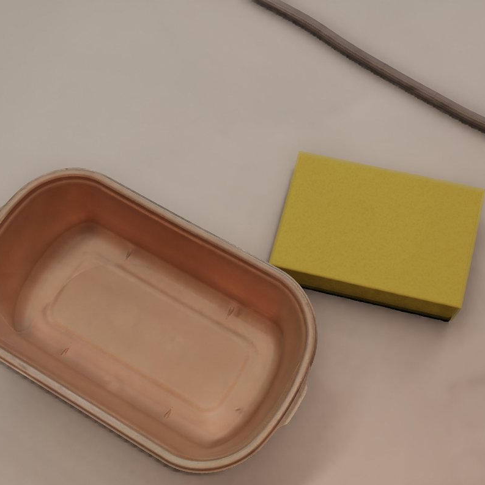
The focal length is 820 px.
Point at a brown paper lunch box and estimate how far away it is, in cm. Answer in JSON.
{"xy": [185, 318], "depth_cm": 47.3}
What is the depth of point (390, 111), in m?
0.50
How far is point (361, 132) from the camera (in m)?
0.50
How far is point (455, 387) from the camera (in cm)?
45.4
